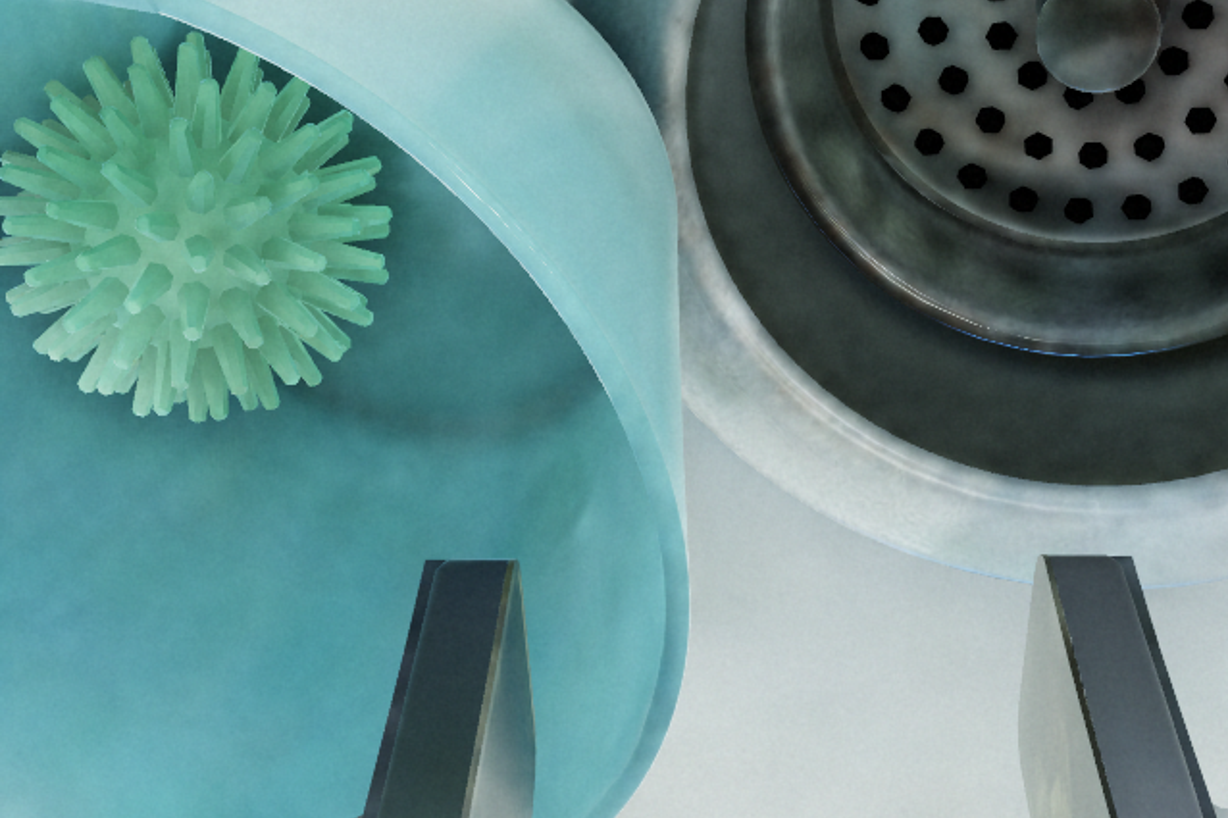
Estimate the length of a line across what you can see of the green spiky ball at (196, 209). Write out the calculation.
True size ≈ 4.0 cm
Endpoints: (196, 33), (196, 421)
Size in pixels = 421 - 33 = 388 px
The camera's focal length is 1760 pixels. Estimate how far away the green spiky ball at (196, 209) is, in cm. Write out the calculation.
Distance from the camera = focal length · true size / size in pixels = 1760 · 4.0 / 388 = 18.1 cm
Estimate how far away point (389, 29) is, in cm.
13.7
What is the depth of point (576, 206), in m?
0.139
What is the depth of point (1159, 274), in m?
0.232
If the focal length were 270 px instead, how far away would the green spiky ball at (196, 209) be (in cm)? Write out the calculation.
Distance from the camera = focal length · true size / size in pixels = 270 · 4.0 / 388 = 2.8 cm
